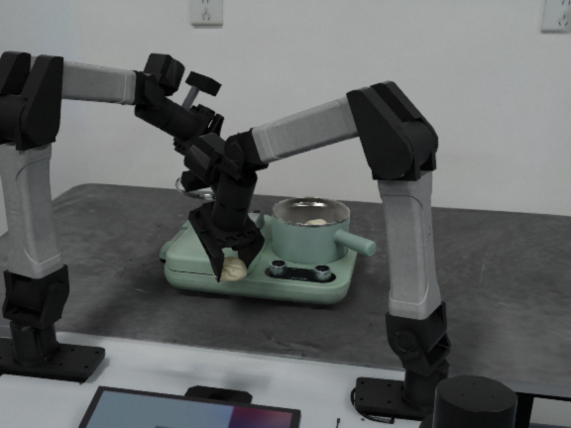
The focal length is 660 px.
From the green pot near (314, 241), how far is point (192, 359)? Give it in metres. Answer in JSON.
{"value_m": 0.34}
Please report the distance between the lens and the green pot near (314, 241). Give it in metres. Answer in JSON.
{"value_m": 1.27}
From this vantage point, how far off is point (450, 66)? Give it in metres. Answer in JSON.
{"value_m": 1.64}
